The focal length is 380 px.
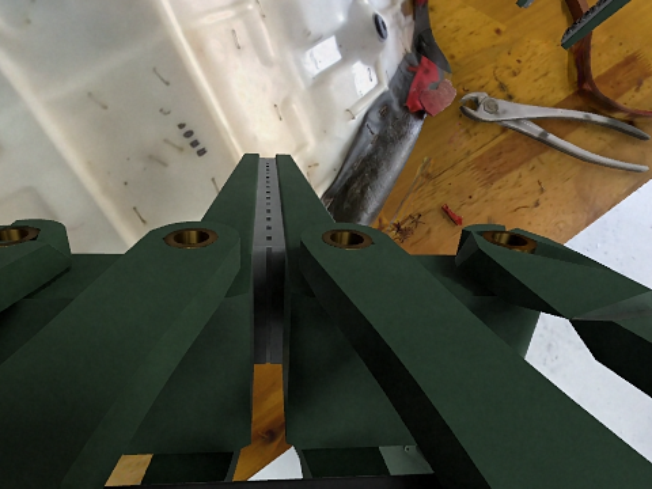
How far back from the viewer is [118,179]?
174 millimetres

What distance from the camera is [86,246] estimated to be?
183 mm

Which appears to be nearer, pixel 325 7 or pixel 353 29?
pixel 325 7

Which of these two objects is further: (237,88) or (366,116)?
(366,116)

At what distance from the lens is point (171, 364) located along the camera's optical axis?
29mm

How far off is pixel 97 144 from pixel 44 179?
30mm

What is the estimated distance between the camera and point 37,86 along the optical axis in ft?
0.495

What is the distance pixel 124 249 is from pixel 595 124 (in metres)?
0.431

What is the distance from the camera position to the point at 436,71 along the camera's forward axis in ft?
1.189

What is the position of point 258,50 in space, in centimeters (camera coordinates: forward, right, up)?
(19.9, -3.6, 10.1)

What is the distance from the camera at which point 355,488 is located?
0.075 feet

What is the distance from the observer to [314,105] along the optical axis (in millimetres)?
237

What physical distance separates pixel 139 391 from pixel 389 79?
321mm

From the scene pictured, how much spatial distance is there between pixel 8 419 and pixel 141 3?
176 millimetres

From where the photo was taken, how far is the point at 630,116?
39.8 cm

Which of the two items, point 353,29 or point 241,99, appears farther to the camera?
point 353,29

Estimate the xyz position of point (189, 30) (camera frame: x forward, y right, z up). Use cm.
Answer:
(16.0, -5.9, 9.2)

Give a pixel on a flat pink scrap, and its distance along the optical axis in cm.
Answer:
(442, 101), 31.7 cm

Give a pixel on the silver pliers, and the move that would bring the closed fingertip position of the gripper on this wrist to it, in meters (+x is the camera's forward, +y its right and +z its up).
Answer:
(482, 101), offset (0.256, 0.163, 0.118)
